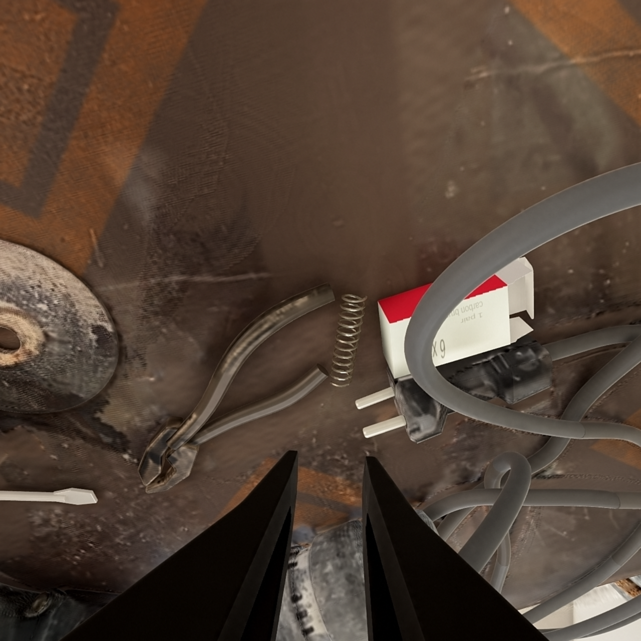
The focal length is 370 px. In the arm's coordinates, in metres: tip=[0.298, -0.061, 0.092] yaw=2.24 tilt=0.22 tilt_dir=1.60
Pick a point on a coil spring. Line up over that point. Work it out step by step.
Coil spring: pixel (335, 370)
Where the gripper would land: (309, 343)
Gap right in the picture ~ 0.011 m
Gap up in the picture ~ -0.009 m
Picture right, in the arm's axes = (cos(yaw), sin(yaw)) = (cos(2.24), sin(2.24)) = (-0.620, 0.784)
Picture up, in the arm's axes = (-sin(yaw), cos(yaw)) = (-0.784, -0.620)
Move = gap right * picture right + gap up * picture up = 0.011 * (-0.620, 0.784) + (-0.009) * (-0.784, -0.620) = (0.000, 0.014) m
Target = tip + move = (0.298, -0.061) + (0.000, 0.014) = (0.298, -0.047) m
Distance to move = sqrt(0.000**2 + 0.014**2) = 0.014 m
Lined up already (within 0.02 m)? 0.014 < 0.02, so yes
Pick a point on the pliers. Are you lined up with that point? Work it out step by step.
Pliers: pixel (182, 451)
Where the gripper would land: (309, 343)
Gap right in the picture ~ -0.063 m
Gap up in the picture ~ -0.054 m
Picture right, in the arm's axes = (cos(yaw), sin(yaw)) = (cos(2.24), sin(2.24)) = (-0.620, 0.784)
Picture up, in the arm's axes = (-sin(yaw), cos(yaw)) = (-0.784, -0.620)
Move = gap right * picture right + gap up * picture up = -0.063 * (-0.620, 0.784) + (-0.054) * (-0.784, -0.620) = (0.081, -0.016) m
Target = tip + move = (0.298, -0.061) + (0.081, -0.016) = (0.379, -0.077) m
Distance to move = sqrt(0.081**2 + (-0.016)**2) = 0.083 m
Lined up (within 0.02 m)? 0.083 >= 0.02, so no
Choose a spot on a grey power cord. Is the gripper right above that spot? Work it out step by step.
Grey power cord: pixel (436, 392)
Where the gripper would land: (309, 343)
Gap right in the picture ~ 0.042 m
Gap up in the picture ~ 0.006 m (measured in the arm's xy plane; from this camera angle, the point appears below the landing spot)
Picture right, in the arm's axes = (cos(yaw), sin(yaw)) = (cos(2.24), sin(2.24)) = (-0.620, 0.784)
Picture up, in the arm's axes = (-sin(yaw), cos(yaw)) = (-0.784, -0.620)
Move = gap right * picture right + gap up * picture up = 0.042 * (-0.620, 0.784) + 0.006 * (-0.784, -0.620) = (-0.031, 0.029) m
Target = tip + move = (0.298, -0.061) + (-0.031, 0.029) = (0.267, -0.032) m
Distance to move = sqrt((-0.031)**2 + 0.029**2) = 0.042 m
Lined up (within 0.02 m)? 0.042 >= 0.02, so no
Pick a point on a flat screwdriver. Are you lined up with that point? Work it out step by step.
Flat screwdriver: pixel (89, 498)
Where the gripper would land: (309, 343)
Gap right in the picture ~ -0.118 m
Gap up in the picture ~ -0.091 m
Picture right, in the arm's axes = (cos(yaw), sin(yaw)) = (cos(2.24), sin(2.24)) = (-0.620, 0.784)
Picture up, in the arm's axes = (-sin(yaw), cos(yaw)) = (-0.784, -0.620)
Move = gap right * picture right + gap up * picture up = -0.118 * (-0.620, 0.784) + (-0.091) * (-0.784, -0.620) = (0.145, -0.036) m
Target = tip + move = (0.298, -0.061) + (0.145, -0.036) = (0.443, -0.097) m
Distance to move = sqrt(0.145**2 + (-0.036)**2) = 0.149 m
Lined up (within 0.02 m)? 0.149 >= 0.02, so no
